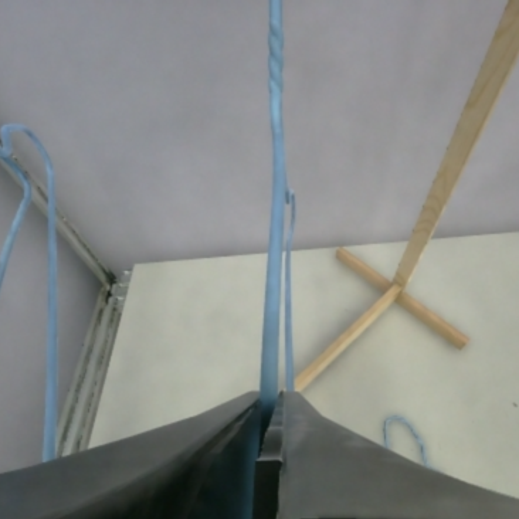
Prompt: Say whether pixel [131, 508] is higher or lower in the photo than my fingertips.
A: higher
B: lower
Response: B

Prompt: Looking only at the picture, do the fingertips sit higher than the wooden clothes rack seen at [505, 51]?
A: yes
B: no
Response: B

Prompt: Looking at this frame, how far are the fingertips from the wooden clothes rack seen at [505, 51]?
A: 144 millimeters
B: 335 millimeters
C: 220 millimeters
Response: B

